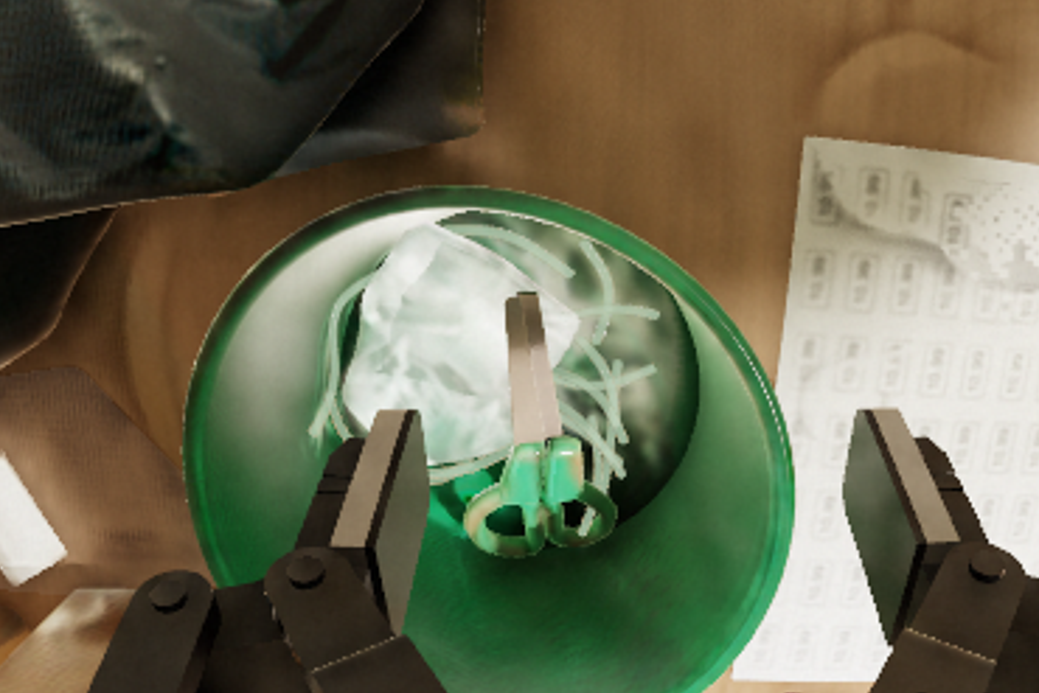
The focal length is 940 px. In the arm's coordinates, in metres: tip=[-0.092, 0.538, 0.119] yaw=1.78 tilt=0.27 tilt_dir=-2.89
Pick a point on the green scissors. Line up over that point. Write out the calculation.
Green scissors: at (543, 411)
Spot straight below the gripper: (625, 276)
Offset right in the picture ≈ -0.024 m
Offset up in the picture ≈ -0.033 m
Picture right, in the arm's axes = (cos(yaw), sin(yaw)) = (cos(1.78), sin(1.78)) = (-0.208, 0.978)
Picture up, in the arm's axes = (-sin(yaw), cos(yaw)) = (-0.978, -0.208)
Move = offset right · picture right + offset up · picture up = -0.024 · (-0.208, 0.978) + (-0.033) · (-0.978, -0.208) = (0.037, -0.017) m
Target = tip + move = (-0.092, 0.538) + (0.037, -0.017) = (-0.055, 0.521) m
Distance to move = √(0.037² + (-0.017)²) = 0.041 m
Lined up already (within 0.02 m)? 0.041 ≥ 0.02, so no
